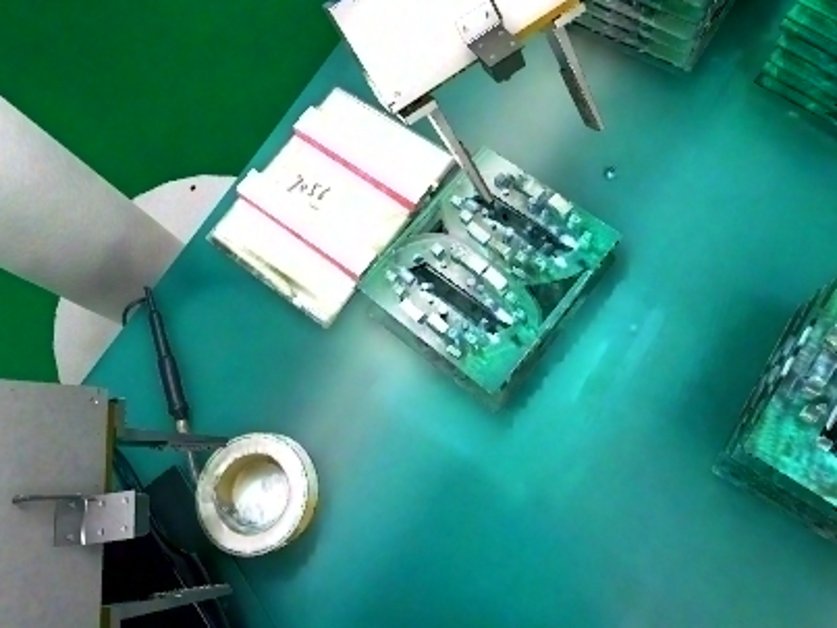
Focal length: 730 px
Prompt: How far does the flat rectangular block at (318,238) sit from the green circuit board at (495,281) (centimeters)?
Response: 18.3 centimeters

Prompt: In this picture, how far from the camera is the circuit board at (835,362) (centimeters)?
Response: 47.7 centimeters

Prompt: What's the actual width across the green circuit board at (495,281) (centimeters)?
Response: 15.4 centimeters

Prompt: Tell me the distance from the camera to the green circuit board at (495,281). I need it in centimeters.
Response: 61.0 centimeters

